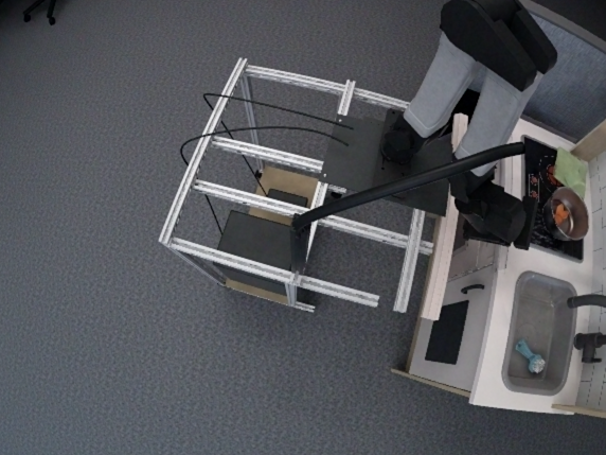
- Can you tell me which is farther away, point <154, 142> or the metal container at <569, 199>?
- Point <154, 142>
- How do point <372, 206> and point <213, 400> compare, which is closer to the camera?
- Point <213, 400>
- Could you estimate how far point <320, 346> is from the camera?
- Around 1184mm
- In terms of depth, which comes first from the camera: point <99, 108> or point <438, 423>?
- Point <438, 423>
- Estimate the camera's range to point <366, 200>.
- Around 310mm
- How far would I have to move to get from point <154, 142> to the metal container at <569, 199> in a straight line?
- Around 1494mm
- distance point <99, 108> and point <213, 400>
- Around 1417mm
